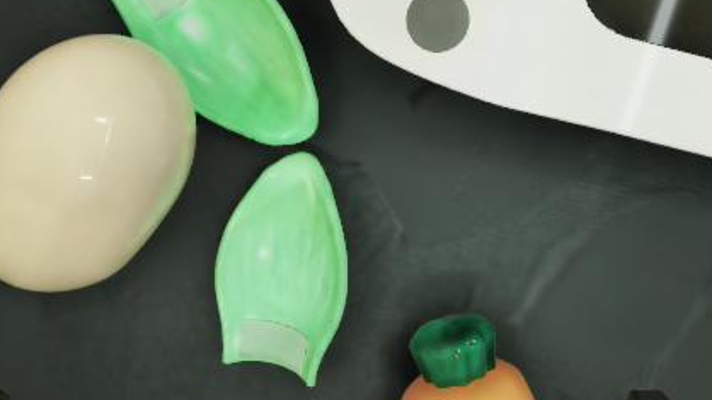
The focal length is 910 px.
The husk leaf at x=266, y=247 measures 3 cm across.
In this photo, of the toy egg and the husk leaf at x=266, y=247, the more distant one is the husk leaf.
